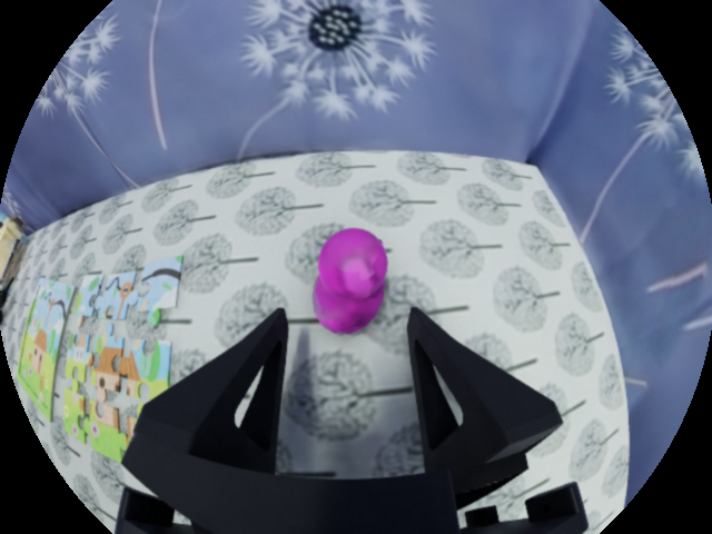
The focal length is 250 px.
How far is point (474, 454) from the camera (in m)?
0.046
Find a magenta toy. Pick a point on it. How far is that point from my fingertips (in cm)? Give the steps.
Where the fingertips would meet: pixel (347, 318), depth ~ 11.2 cm
Magenta toy: pixel (359, 296), depth ~ 12.0 cm
Ahead = object depth - fingertip depth = 12.0 - 11.2 = 0.8 cm
Right of the fingertips ~ 0.6 cm
Down from the fingertips ~ -0.9 cm
Straight-line distance = sqrt(ahead**2 + right**2 + down**2) = sqrt(0.8**2 + 0.6**2 + (-0.9)**2) = 1.3 cm
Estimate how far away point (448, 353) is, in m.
0.070
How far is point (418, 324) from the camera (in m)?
0.096
